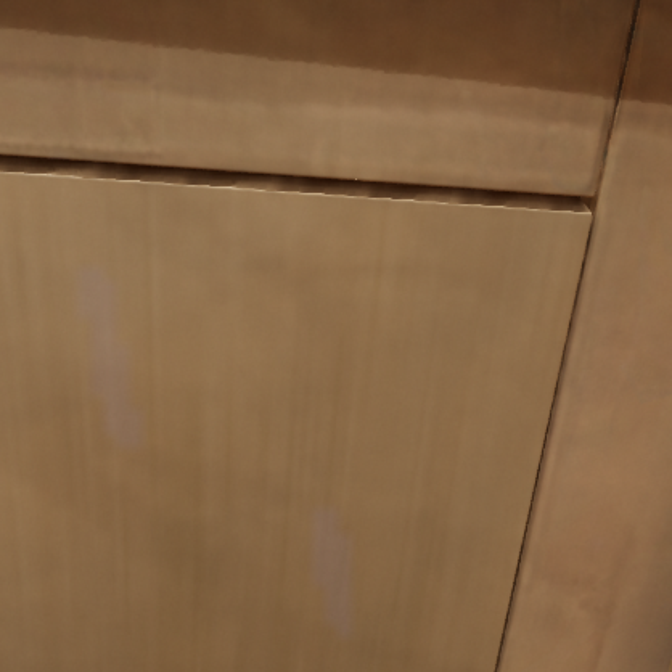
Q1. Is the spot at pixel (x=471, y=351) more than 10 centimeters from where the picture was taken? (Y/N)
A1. Y

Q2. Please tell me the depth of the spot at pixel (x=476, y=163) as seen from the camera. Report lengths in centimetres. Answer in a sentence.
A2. It's about 29.6 centimeters away.

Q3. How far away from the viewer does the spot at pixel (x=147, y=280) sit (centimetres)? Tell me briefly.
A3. Maybe 30.9 centimeters.

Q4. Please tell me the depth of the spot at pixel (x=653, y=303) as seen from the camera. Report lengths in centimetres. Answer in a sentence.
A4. The spot at pixel (x=653, y=303) sits about 32.3 centimeters away.

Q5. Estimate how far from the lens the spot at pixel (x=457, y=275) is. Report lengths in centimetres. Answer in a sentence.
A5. The spot at pixel (x=457, y=275) sits about 31.3 centimeters away.

